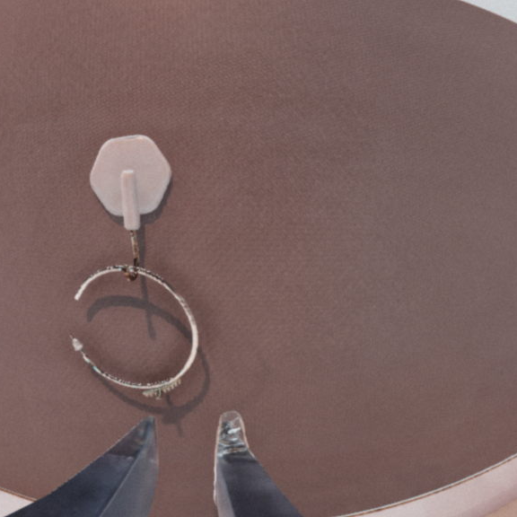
### Looking at the image, how far left or right of the fingertips is the white hook seen at [127, 160]?
left: 2.5 cm

### Compute the x-y correction (tool frame, no approach) needed to point the gripper at the surface at [299, 60].
right: 3.9 cm, up: 11.6 cm

### Tell me the along-axis distance from the gripper's tips to the white hook seen at [127, 160].
4.7 cm

### whats the distance gripper tips -> the thin metallic hoop seen at [160, 386]
4.7 cm

